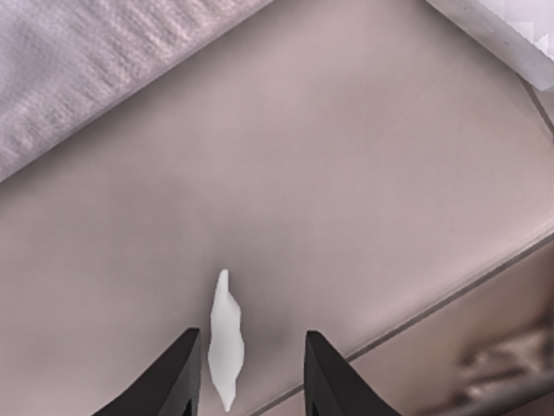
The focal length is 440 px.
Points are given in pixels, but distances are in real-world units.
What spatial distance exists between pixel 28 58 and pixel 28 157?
19 millimetres

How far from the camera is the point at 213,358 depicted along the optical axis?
0.374 feet

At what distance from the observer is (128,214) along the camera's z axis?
0.100m

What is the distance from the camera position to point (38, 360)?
4.67 inches

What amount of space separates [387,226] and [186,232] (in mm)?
48

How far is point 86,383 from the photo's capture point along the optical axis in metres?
0.124

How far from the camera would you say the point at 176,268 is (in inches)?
4.27

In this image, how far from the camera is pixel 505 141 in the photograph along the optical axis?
10.2cm

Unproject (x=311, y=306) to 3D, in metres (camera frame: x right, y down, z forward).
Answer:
(0.009, 0.025, 0.118)

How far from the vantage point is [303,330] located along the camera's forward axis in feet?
0.398

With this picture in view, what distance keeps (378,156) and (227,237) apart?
40 millimetres

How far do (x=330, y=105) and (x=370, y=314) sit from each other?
0.058 meters

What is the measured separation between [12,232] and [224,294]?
0.170 ft

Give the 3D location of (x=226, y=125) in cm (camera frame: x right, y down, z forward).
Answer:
(-1.1, -1.8, 9.4)

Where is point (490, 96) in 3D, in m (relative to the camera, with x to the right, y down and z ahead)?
(0.047, -0.025, 0.097)

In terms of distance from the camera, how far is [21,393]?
124 millimetres

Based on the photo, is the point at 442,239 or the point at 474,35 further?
the point at 442,239

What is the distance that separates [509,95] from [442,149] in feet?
0.059

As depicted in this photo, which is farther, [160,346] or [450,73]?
[160,346]

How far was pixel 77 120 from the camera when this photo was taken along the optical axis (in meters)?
0.081
